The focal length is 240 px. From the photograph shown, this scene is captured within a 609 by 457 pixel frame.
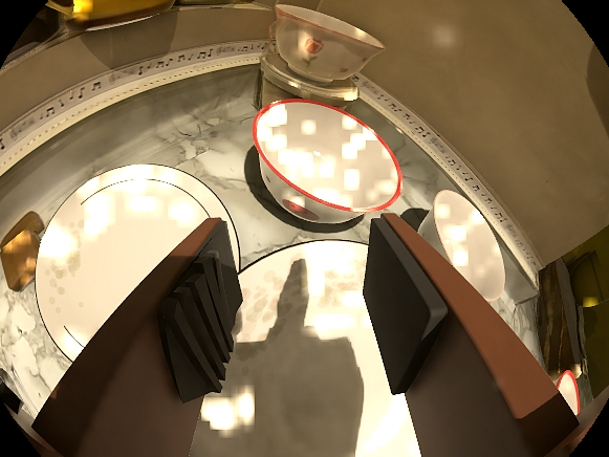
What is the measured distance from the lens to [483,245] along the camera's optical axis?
203 mm

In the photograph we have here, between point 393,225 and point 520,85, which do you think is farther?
point 520,85

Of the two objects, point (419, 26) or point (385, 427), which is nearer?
point (385, 427)

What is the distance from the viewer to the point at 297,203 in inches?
5.95

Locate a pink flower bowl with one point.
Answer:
(323, 44)

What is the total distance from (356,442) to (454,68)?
1.139 feet

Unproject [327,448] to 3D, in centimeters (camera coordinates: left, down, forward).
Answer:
(-1.4, 13.8, 10.4)

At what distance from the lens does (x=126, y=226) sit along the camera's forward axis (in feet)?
0.447

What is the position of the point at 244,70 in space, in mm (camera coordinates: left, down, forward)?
(63, -166, 207)

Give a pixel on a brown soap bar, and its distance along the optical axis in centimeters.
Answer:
(36, 245), 9.1 centimeters

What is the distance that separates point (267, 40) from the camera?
21.9 cm

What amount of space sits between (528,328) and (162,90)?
57.3 centimetres

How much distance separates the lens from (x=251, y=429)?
9.7cm

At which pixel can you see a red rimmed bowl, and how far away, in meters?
(301, 175), 0.208 meters

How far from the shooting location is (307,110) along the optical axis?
0.630ft

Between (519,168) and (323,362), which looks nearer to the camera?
(323,362)

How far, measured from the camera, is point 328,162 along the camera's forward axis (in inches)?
8.75

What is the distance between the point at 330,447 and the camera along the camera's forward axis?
0.345 ft

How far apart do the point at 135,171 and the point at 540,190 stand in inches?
16.10

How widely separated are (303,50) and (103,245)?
213mm
